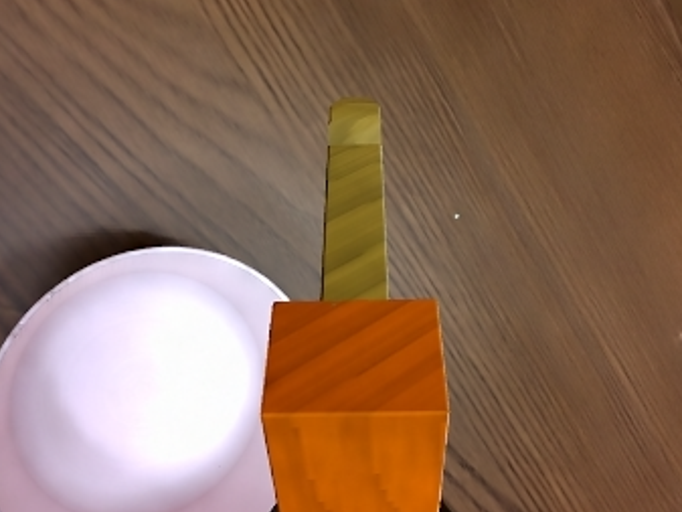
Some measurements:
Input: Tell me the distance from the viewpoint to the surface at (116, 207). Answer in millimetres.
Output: roughly 296 mm
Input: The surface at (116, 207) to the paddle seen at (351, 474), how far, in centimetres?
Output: roughly 26.3 cm
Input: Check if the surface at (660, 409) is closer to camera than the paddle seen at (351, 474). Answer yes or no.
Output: no
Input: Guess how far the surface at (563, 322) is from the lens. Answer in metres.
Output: roughly 0.404 m
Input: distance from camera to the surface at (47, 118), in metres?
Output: roughly 0.283 m
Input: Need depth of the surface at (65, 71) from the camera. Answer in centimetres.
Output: roughly 28.5 cm
